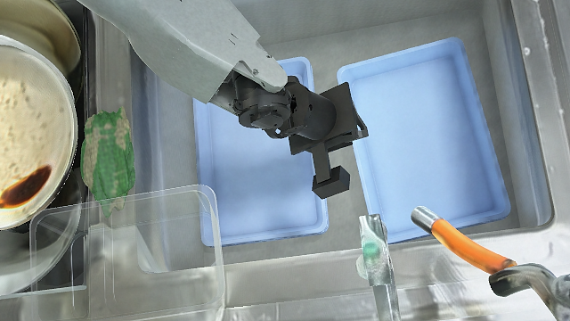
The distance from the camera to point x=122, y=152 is 92.7 centimeters.
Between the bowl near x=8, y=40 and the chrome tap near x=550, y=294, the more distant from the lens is the bowl.
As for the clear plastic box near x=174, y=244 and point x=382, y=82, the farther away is point x=382, y=82.
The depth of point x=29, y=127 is 100.0 centimeters.
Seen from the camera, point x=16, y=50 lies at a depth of 99.8 centimeters.
